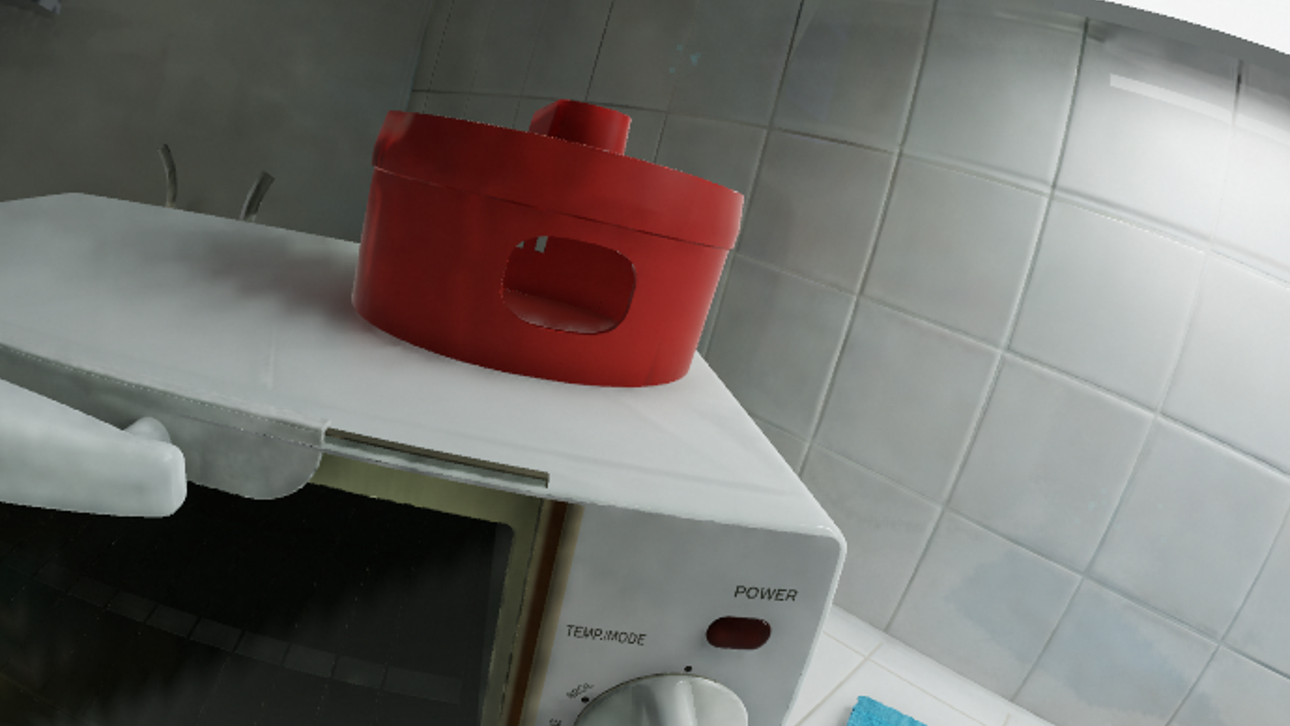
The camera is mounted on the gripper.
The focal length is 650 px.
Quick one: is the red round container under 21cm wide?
Yes.
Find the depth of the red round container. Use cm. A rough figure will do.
Looks like 15cm.
